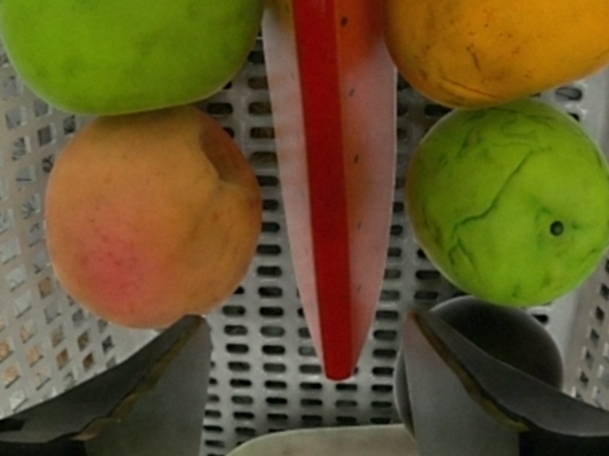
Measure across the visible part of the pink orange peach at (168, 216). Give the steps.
Real span ≈ 6.9 cm
Edges: (45, 233), (262, 204)
Apparent span = sqrt((262 - 45)^2 + (233 - 204)^2) = 219 px
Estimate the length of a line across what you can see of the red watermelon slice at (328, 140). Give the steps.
Real span ≈ 4.1 cm
Edges: (277, 147), (395, 132)
Apparent span = sqrt((395 - 277)^2 + (147 - 132)^2) = 119 px
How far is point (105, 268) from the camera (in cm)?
18.1
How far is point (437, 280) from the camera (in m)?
0.26
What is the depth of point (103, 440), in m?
0.08
